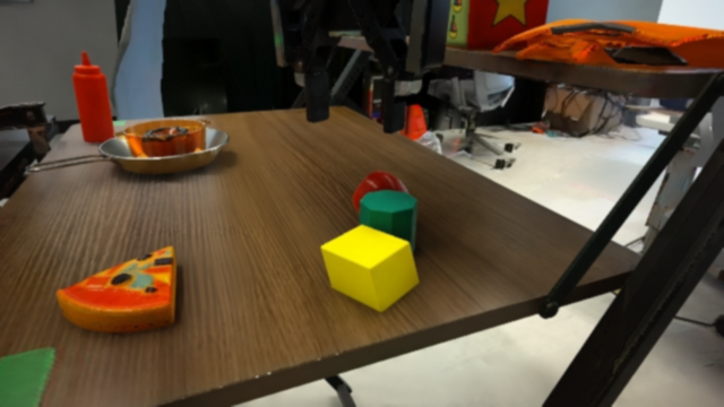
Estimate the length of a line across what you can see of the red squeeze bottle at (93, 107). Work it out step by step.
Actual span: about 8.6 cm
Edge pixels: (88, 73), (99, 142)
Span in the image = sqrt((99 - 88)^2 + (142 - 73)^2) = 70 px
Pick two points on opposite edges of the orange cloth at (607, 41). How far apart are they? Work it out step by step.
Actual span: about 2.5 cm
Edge pixels: (607, 62), (609, 21)
Span in the image = sqrt((609 - 607)^2 + (62 - 21)^2) = 41 px
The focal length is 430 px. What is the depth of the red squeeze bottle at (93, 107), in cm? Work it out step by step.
Distance from the camera = focal length * actual span / span in the image = 430 * 8.6 / 70 = 52.8 cm
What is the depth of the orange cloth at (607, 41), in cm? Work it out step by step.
Distance from the camera = focal length * actual span / span in the image = 430 * 2.5 / 41 = 26.2 cm
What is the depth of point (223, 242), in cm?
32.5
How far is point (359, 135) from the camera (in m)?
0.626
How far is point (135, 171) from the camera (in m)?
0.459
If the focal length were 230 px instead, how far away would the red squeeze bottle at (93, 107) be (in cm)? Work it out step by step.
Distance from the camera = focal length * actual span / span in the image = 230 * 8.6 / 70 = 28.3 cm
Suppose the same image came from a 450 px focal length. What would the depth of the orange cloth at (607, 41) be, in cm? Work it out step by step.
Distance from the camera = focal length * actual span / span in the image = 450 * 2.5 / 41 = 27.4 cm
